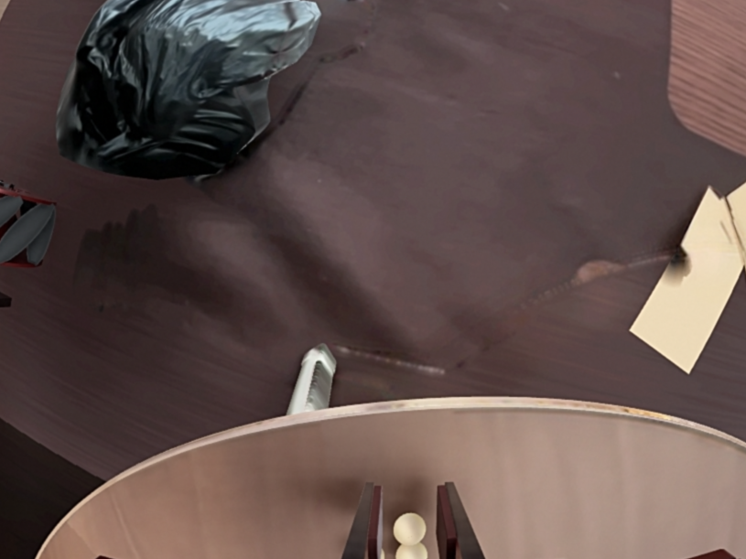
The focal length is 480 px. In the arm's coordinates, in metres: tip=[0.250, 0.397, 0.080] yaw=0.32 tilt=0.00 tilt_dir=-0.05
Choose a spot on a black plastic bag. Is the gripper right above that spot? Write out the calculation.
Black plastic bag: pixel (145, 56)
Spot straight below the gripper: (408, 497)
Error right in the image: about -0.229 m
Error up in the image: about 0.285 m
Image right, in the arm's axes = (cos(yaw), sin(yaw)) = (cos(0.32), sin(0.32)) = (0.949, 0.315)
Image up, in the arm's axes = (-sin(yaw), cos(yaw)) = (-0.315, 0.949)
Move = error right * image right + error up * image up = -0.229 * (0.949, 0.315) + 0.285 * (-0.315, 0.949) = (-0.307, 0.198) m
Goal = tip + move = (0.250, 0.397) + (-0.307, 0.198) = (-0.057, 0.595) m
Distance to move = sqrt((-0.307)^2 + 0.198^2) = 0.365 m
Lined up (within 0.02 m)? 0.365 >= 0.02, so no
